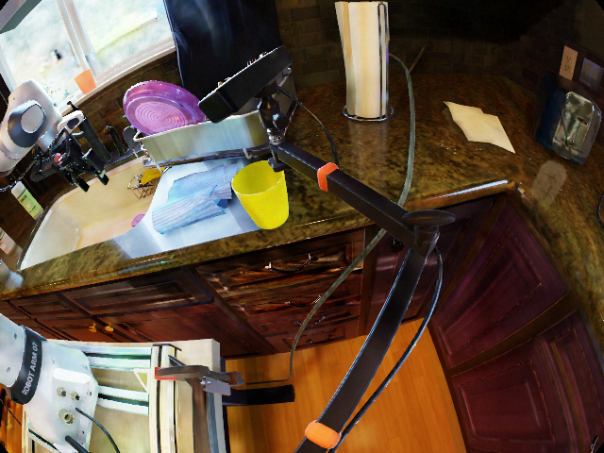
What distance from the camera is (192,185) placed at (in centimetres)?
50.7

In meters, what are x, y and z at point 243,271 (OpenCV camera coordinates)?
(-0.112, 0.087, 0.481)

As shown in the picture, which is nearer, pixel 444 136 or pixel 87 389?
pixel 87 389

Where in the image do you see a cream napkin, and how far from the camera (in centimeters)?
(472, 129), 47.7 centimeters

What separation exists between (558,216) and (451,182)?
23.3 cm

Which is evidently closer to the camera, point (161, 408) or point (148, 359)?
point (161, 408)

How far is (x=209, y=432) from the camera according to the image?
0.787 ft

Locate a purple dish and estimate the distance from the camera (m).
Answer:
[147,103], 0.372 m

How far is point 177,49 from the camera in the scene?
58.0cm

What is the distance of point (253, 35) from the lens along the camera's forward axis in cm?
59.8

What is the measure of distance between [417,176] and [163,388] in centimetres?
53.8

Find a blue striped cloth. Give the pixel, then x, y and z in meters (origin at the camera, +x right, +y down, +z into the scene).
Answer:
(213, 193), at (-0.147, -0.054, 0.407)

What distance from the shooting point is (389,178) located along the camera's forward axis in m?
0.425

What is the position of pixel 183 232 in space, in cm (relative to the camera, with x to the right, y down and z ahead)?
(-21.2, 1.1, 42.4)

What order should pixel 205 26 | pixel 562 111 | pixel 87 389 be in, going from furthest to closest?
1. pixel 205 26
2. pixel 562 111
3. pixel 87 389

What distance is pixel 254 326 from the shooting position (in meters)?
0.691

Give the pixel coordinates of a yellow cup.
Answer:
(249, 180)

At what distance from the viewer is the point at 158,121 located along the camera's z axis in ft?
1.416

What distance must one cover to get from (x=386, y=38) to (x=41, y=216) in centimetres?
132.4

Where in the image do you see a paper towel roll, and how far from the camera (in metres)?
[364,53], 0.445 metres

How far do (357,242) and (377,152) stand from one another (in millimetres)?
184

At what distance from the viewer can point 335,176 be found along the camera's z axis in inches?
10.13

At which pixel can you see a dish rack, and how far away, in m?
(251, 140), 0.457 m
